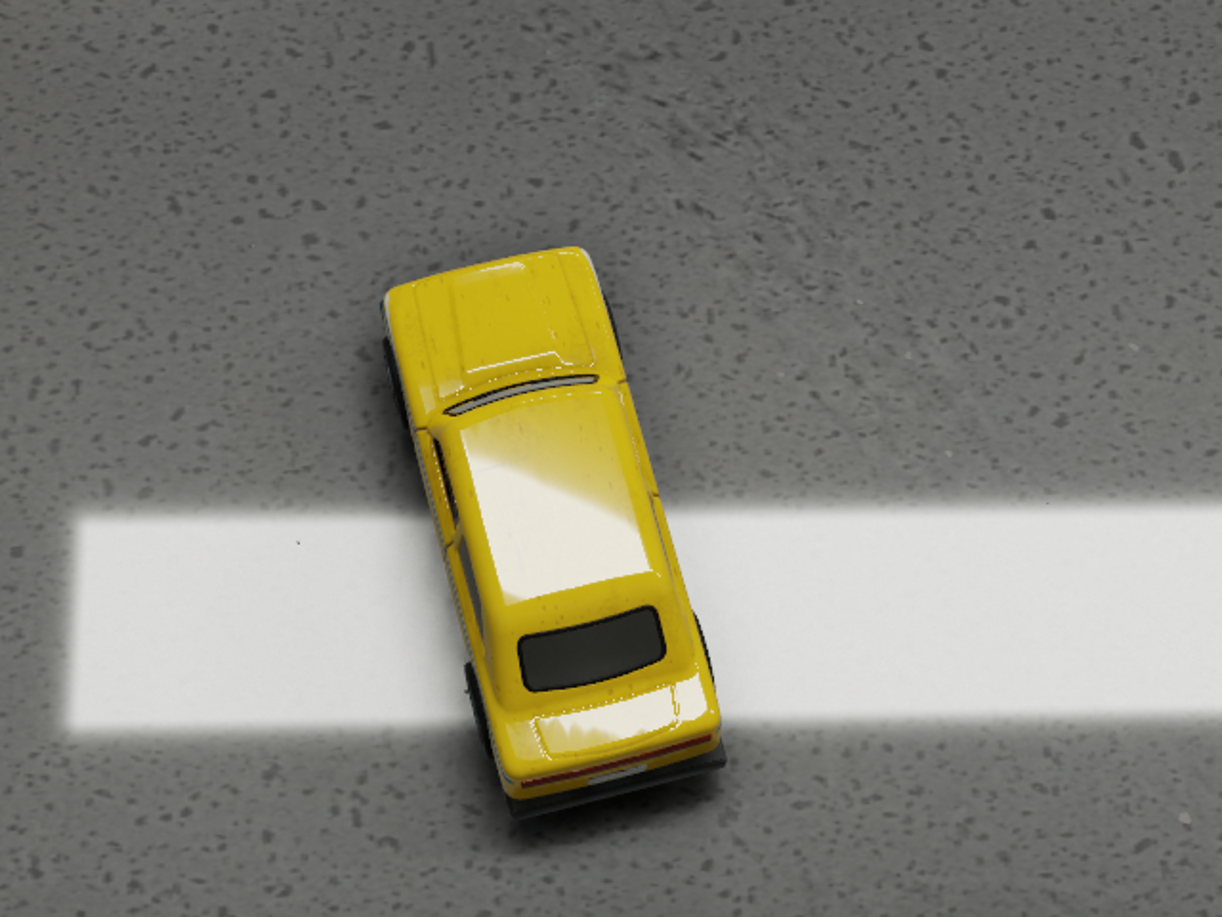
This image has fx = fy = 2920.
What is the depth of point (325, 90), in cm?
59.1
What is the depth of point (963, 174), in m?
0.591
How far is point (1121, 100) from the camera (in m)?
0.599
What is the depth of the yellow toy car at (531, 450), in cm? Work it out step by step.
Actual size ~ 10.3 cm
Edge pixels: (484, 263), (619, 794)
Size in the image = sqrt((619 - 484)**2 + (794 - 263)**2) = 548 px
Depth = focal length * actual size / size in the image = 2920 * 10.3 / 548 = 54.9 cm
